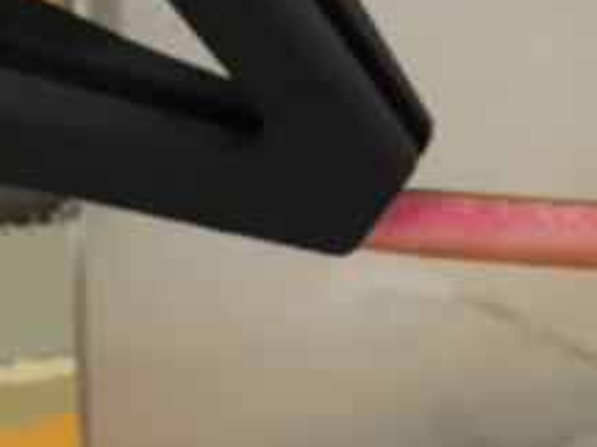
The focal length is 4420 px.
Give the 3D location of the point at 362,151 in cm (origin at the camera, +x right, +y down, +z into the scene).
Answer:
(0.7, -0.7, 45.7)

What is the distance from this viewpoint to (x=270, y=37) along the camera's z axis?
45.2 centimetres

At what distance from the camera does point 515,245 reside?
0.46 meters

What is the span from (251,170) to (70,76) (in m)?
0.03

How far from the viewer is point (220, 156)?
1.507ft

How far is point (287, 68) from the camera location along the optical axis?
45.3 centimetres

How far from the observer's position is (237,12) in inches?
17.75

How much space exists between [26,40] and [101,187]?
0.02m

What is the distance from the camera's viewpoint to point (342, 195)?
1.509 feet

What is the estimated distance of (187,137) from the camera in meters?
0.46

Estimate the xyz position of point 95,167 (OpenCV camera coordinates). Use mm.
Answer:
(-21, -6, 462)

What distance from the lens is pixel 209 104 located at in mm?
471

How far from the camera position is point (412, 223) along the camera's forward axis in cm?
46.3

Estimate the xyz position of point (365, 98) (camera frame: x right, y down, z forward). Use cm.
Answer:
(0.7, -1.3, 45.5)
